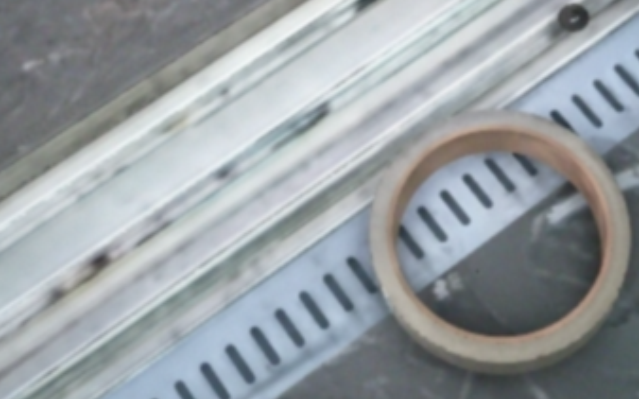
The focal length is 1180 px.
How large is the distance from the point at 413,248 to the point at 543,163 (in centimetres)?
6.0

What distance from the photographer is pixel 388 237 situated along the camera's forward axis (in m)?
0.425

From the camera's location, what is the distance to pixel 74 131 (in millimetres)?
490

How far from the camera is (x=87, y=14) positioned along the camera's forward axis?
1.641 ft

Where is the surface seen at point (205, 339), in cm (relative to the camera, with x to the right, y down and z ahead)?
(-4.1, 5.1, 44.9)

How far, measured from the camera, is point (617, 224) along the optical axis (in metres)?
0.415

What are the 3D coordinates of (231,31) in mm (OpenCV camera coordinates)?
(-36, -70, 496)

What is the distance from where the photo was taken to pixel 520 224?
44.4 centimetres

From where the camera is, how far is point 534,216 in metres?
0.445

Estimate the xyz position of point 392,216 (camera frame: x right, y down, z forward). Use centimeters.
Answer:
(2.6, 0.6, 42.7)

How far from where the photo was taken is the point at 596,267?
435mm

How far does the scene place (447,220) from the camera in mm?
451

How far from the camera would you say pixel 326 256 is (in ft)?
1.486
